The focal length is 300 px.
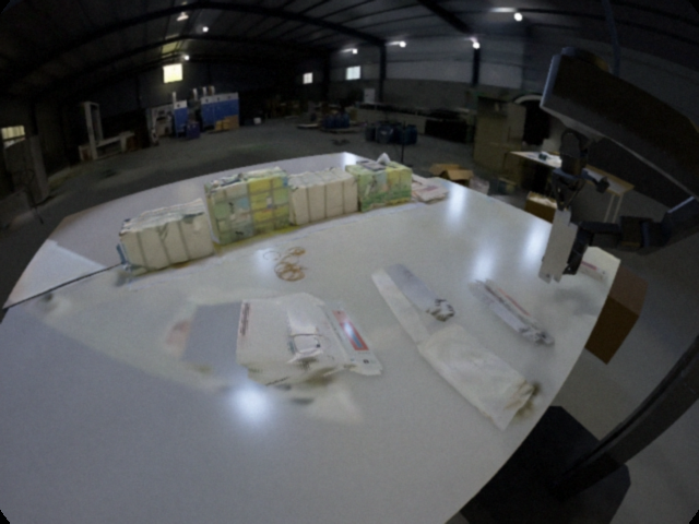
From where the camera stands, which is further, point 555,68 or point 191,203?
point 191,203

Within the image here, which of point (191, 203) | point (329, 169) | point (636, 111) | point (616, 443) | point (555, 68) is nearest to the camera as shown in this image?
point (636, 111)

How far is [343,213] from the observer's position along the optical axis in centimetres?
122.7

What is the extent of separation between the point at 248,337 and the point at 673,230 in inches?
45.94

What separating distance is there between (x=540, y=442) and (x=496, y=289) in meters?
0.743

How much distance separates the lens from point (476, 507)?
0.714m

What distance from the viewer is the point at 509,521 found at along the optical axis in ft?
2.010

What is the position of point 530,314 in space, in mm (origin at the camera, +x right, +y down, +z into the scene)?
(482, 141, 679)

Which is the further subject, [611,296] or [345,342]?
[611,296]

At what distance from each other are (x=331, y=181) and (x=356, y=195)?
142 millimetres

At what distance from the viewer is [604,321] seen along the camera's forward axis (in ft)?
4.517

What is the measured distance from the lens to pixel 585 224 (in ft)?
2.421

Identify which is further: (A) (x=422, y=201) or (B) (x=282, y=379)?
(A) (x=422, y=201)

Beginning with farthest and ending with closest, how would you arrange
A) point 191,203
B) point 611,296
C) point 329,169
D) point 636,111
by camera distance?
1. point 611,296
2. point 329,169
3. point 191,203
4. point 636,111

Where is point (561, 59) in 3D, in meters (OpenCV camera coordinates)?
(0.280, -0.267, 0.252)

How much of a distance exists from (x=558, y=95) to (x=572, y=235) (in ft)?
1.533

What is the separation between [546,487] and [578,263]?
0.826m

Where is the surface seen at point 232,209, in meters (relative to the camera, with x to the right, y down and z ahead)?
(-0.404, -0.182, 0.952)

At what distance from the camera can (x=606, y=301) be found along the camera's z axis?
4.425 feet

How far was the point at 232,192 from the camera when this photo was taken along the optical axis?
0.923 metres

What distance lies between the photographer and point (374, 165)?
4.166 feet

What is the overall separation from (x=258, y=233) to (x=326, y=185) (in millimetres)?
319

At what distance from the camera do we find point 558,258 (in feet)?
2.207
